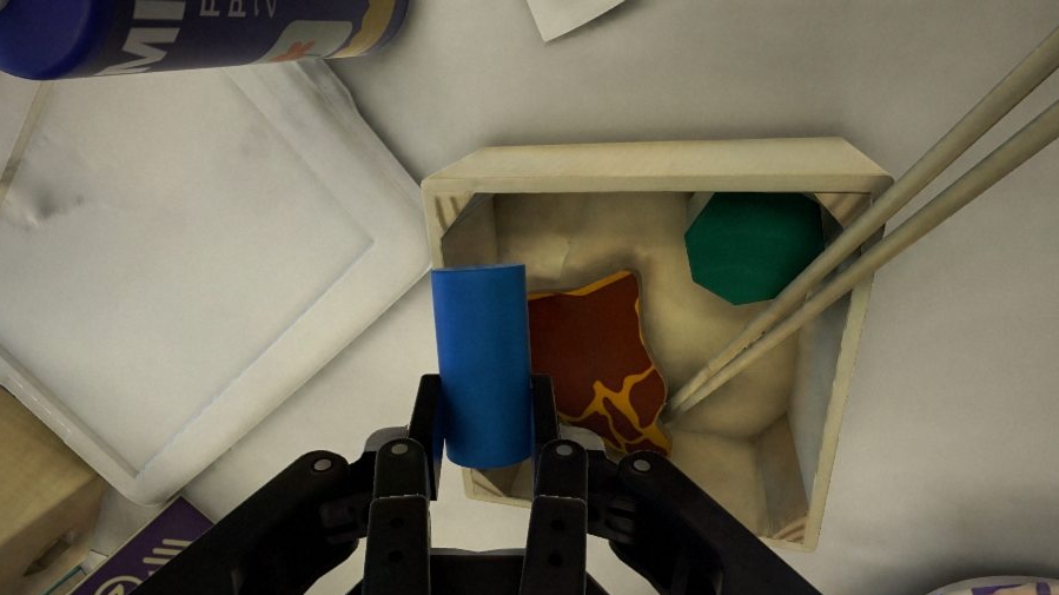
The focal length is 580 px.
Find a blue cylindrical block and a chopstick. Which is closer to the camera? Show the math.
Blue cylindrical block: pixel (483, 325), depth ≈ 17.1 cm
Chopstick: pixel (1018, 149), depth ≈ 11.5 cm
Depths: 11.5 < 17.1
Closer to the camera: chopstick
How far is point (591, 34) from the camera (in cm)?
20.8
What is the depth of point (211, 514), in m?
0.41
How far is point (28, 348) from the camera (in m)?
0.38
